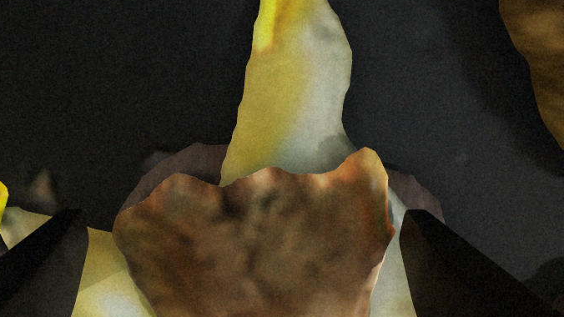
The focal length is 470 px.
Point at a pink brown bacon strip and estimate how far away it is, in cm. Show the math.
Pixel: (262, 275)
Edges: (141, 293), (383, 259)
Size in pixels = sqrt((383 - 141)^2 + (293 - 259)^2) = 244 px
Physical size ≈ 5.8 cm
Depth = focal length * physical size / size in pixels = 470 * 5.8 / 244 = 11.2 cm
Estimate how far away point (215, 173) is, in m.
0.113
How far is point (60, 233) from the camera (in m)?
0.095
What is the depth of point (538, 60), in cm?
10.4
